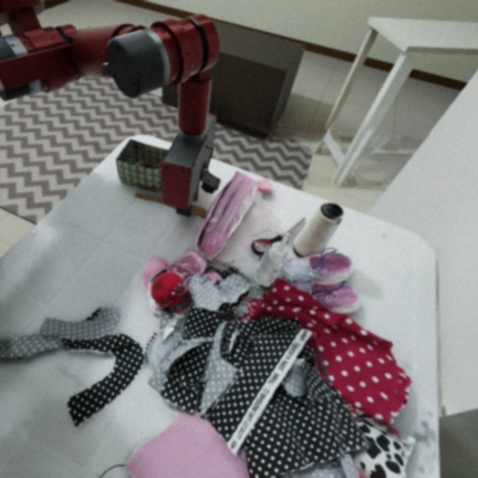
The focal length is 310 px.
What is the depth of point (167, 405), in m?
0.406
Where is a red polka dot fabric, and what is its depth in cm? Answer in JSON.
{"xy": [339, 346], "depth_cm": 44.5}
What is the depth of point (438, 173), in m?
0.749
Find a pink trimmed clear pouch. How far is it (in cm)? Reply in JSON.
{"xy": [226, 206], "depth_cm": 51.3}
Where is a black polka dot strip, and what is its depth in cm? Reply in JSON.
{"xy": [126, 356], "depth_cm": 43.7}
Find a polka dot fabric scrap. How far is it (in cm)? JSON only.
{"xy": [221, 381], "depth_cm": 39.7}
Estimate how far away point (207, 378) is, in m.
0.410
